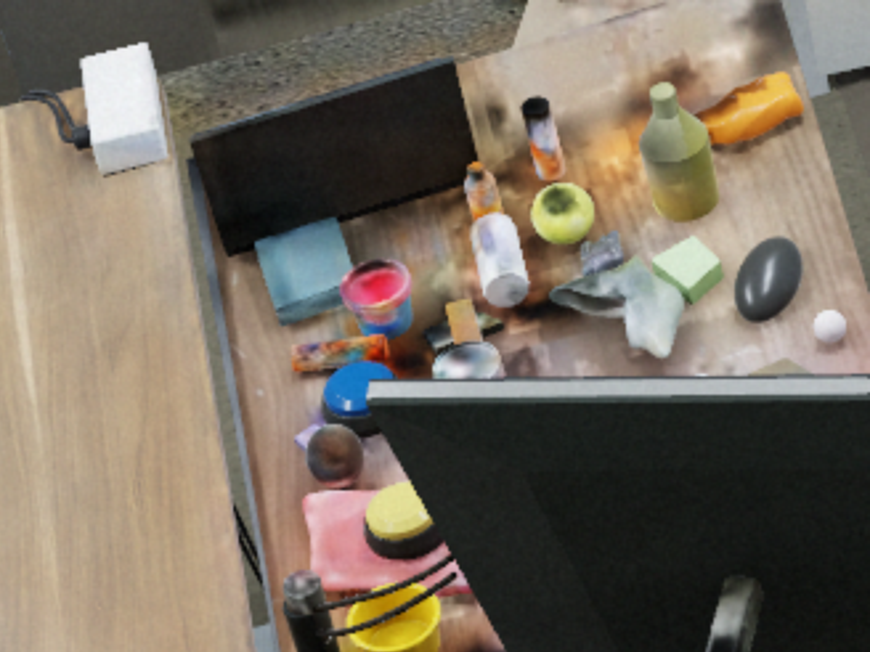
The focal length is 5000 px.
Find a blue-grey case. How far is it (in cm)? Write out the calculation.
Location: (306, 255)
Endpoints: (268, 284), (349, 258)
Size in the image = √((349 - 268)² + (284 - 258)²) = 85 px
Real size ≈ 8.4 cm
Distance from the camera = focal length × real size / size in the image = 5000 × 8.4 / 85 = 494.1 cm
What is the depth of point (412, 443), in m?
4.144
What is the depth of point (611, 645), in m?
4.293
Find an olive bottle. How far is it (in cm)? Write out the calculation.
Location: (685, 170)
Endpoints: (641, 160), (710, 143)
Size in the image = √((710 - 641)² + (160 - 143)²) = 71 px
Real size ≈ 6.8 cm
Distance from the camera = focal length × real size / size in the image = 5000 × 6.8 / 71 = 478.9 cm
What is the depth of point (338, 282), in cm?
490.0
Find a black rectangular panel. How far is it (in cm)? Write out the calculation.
Location: (417, 128)
Endpoints: (206, 197), (467, 116)
Size in the image = √((467 - 206)² + (197 - 116)²) = 273 px
Real size ≈ 26.6 cm
Distance from the camera = focal length × real size / size in the image = 5000 × 26.6 / 273 = 487.2 cm
